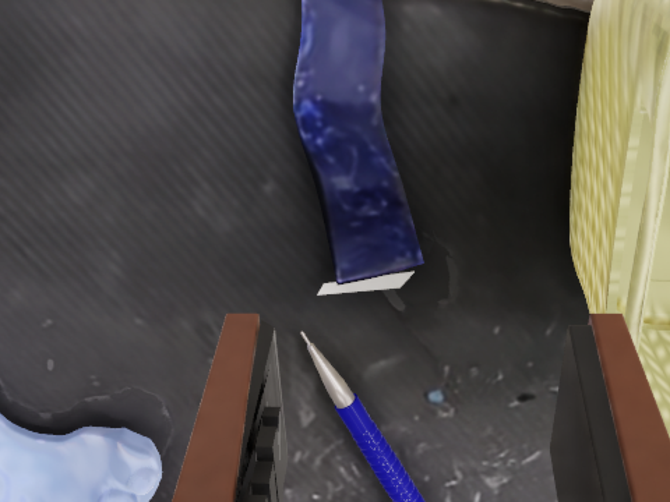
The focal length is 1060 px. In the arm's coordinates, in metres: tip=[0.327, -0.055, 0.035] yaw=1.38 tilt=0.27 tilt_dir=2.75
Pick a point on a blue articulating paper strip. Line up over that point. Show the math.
Blue articulating paper strip: pixel (330, 80)
Where the gripper would land: (377, 131)
Offset right in the picture: about -0.011 m
Offset up in the picture: about 0.013 m
Picture right, in the arm's axes = (cos(yaw), sin(yaw)) = (cos(1.38), sin(1.38)) = (0.190, 0.982)
Picture up, in the arm's axes = (-sin(yaw), cos(yaw)) = (-0.982, 0.190)
Move = offset right * picture right + offset up * picture up = -0.011 * (0.190, 0.982) + 0.013 * (-0.982, 0.190) = (-0.015, -0.008) m
New position = tip + move = (0.327, -0.055) + (-0.015, -0.008) = (0.312, -0.063) m
Length of the move = sqrt((-0.015)^2 + (-0.008)^2) = 0.017 m
Lined up before the move (within 0.02 m)? 0.017 < 0.02, so yes
